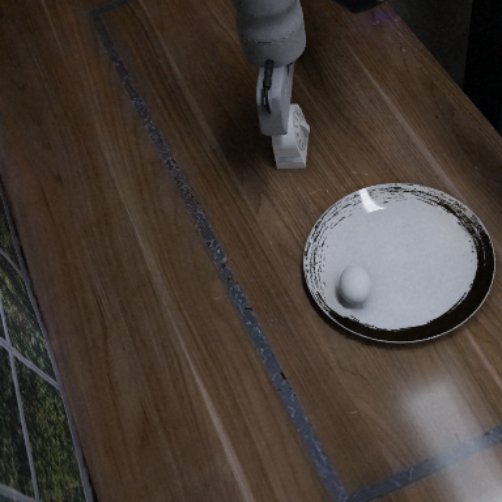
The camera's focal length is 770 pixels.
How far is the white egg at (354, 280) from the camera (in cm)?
104.6
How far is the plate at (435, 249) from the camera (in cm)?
104.3
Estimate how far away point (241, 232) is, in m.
1.141
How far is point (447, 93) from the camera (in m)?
1.230
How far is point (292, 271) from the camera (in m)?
1.091
